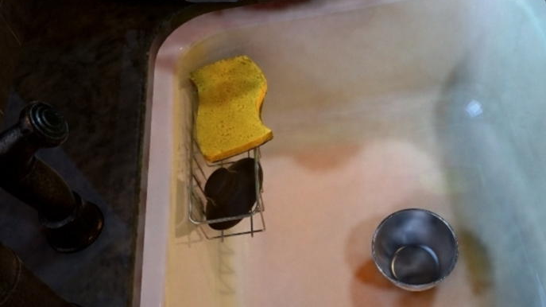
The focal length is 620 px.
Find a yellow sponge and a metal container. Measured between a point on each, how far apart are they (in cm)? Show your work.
Yellow sponge: at (221, 95), depth ≈ 66.7 cm
Metal container: at (423, 256), depth ≈ 70.2 cm
Offset in the image plane ≈ 28.6 cm
Depth offset = 70.2 − 66.7 = 3.5 cm
Straight-line distance = √(offset in the image plane² + depth offset²) = √(28.6² + 3.5²) = 28.8 cm
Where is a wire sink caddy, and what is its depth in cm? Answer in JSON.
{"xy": [192, 221], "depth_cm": 59.1}
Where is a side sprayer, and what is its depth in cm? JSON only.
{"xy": [32, 175], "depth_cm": 44.2}
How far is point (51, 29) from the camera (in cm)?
67.6
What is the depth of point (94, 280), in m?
0.483
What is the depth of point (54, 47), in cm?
65.8
